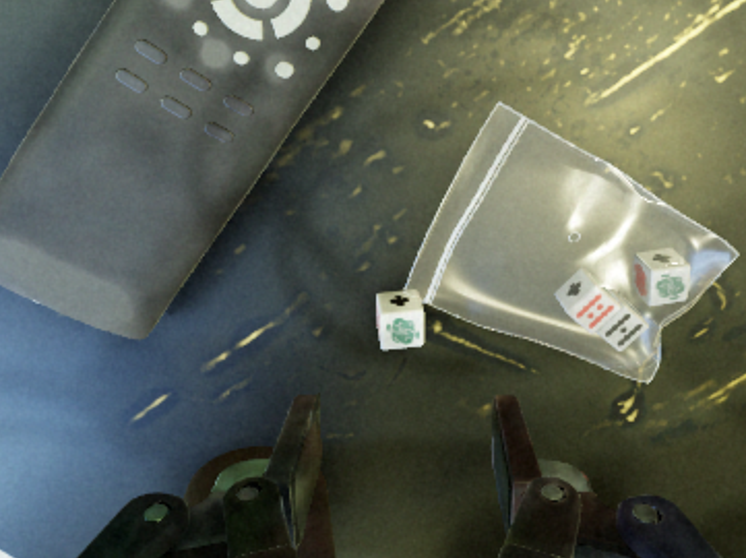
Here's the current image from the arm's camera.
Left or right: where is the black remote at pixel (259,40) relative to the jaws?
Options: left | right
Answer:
left
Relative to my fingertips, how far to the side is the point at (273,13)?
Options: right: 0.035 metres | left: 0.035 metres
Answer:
left: 0.035 metres
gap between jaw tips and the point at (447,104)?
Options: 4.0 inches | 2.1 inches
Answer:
4.0 inches
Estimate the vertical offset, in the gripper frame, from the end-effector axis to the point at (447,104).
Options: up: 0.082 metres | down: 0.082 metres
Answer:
up: 0.082 metres
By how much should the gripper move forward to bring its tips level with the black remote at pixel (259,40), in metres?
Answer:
0.021 metres
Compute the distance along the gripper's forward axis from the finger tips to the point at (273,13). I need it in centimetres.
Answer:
2.0 centimetres
